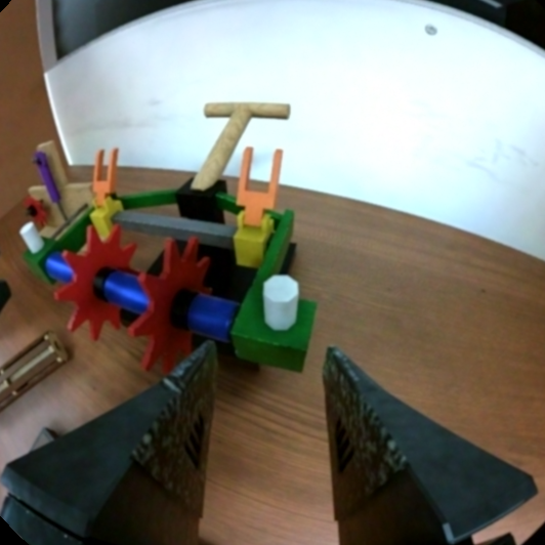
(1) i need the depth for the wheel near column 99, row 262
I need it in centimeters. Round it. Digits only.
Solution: 15
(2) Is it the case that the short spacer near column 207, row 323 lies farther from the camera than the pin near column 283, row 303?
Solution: yes
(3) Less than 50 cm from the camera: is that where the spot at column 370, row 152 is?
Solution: yes
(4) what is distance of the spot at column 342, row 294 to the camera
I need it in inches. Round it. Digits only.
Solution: 12
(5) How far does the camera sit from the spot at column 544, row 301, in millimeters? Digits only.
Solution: 276
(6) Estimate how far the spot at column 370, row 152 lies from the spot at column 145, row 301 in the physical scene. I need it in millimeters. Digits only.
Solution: 410
